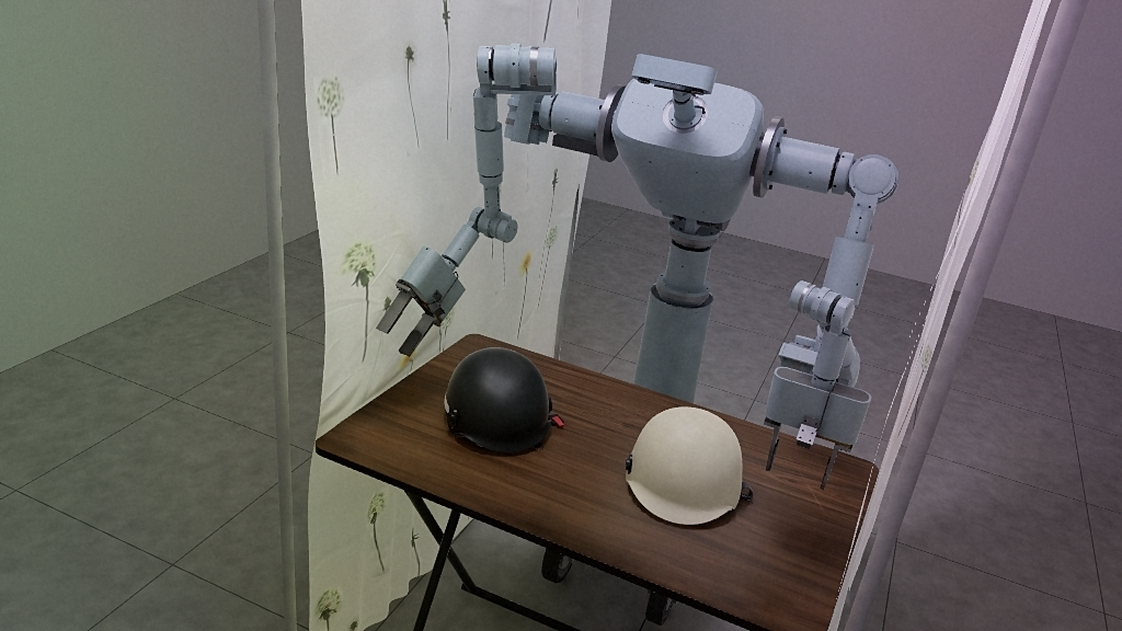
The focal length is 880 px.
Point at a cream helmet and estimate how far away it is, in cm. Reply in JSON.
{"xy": [696, 456], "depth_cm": 159.1}
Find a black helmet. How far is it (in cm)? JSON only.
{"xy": [494, 394], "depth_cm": 172.4}
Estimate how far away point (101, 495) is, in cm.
259.6
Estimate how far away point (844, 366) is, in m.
1.599
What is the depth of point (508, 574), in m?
2.488
